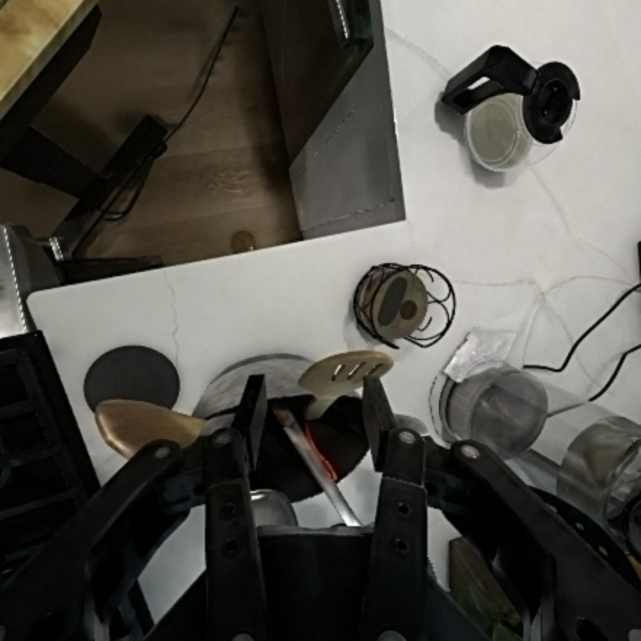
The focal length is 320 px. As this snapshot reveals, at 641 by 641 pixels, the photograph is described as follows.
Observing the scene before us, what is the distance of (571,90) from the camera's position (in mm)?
392

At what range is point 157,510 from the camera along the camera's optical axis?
107 millimetres

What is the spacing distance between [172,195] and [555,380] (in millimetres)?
1295

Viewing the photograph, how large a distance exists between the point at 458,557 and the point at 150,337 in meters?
0.644

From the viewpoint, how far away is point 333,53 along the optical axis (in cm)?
61.4

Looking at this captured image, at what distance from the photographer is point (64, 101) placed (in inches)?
40.19

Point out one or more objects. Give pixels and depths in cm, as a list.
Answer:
- slotted wooden utensil (333, 388): 25.8 cm
- glass coffee pot (522, 108): 38.2 cm

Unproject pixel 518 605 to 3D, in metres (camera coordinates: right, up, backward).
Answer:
(0.051, -0.074, -0.087)

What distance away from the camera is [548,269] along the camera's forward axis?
0.564 meters

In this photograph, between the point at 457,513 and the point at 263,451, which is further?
the point at 263,451

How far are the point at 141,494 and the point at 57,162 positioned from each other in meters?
0.932

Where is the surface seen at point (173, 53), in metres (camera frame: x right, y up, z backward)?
(-0.528, 0.963, -1.079)

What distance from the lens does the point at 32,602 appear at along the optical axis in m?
0.065

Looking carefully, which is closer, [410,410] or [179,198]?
[410,410]

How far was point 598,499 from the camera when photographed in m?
0.338

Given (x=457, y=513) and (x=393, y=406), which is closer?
(x=457, y=513)

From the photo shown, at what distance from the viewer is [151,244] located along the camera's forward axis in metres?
1.183

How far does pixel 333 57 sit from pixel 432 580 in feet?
2.635
